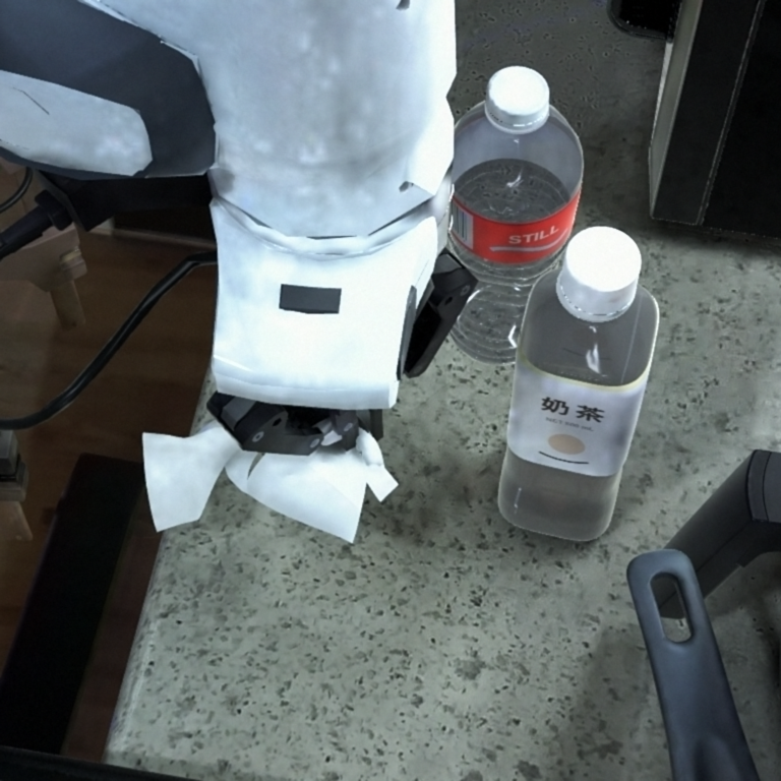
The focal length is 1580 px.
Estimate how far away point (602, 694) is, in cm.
76.8
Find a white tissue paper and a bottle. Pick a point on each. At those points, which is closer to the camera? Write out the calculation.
White tissue paper: pixel (189, 469), depth ≈ 76.4 cm
Bottle: pixel (556, 392), depth ≈ 67.8 cm
Comparison: 67.8 < 76.4
Closer to the camera: bottle
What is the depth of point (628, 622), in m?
0.786
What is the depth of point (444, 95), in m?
0.510
